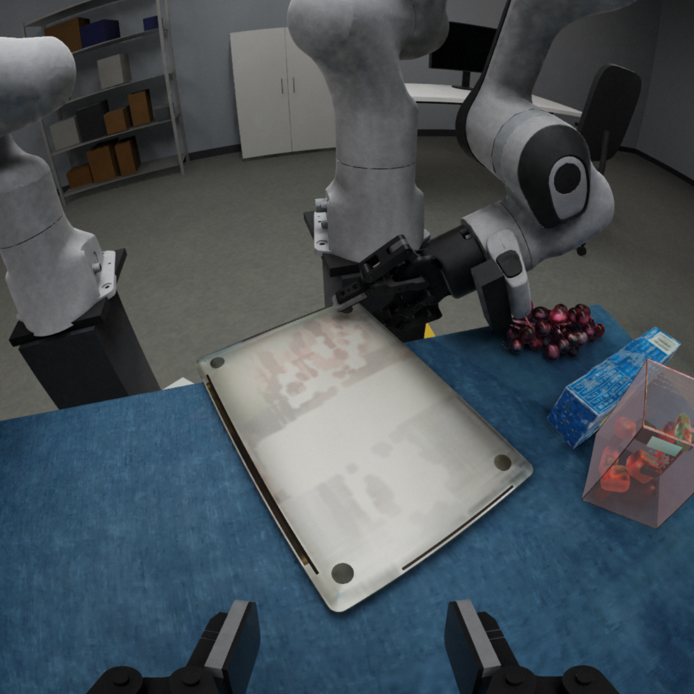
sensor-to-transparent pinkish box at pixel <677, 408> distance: 234 millimeters
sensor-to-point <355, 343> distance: 435 millimeters
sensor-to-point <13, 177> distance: 344 millimeters
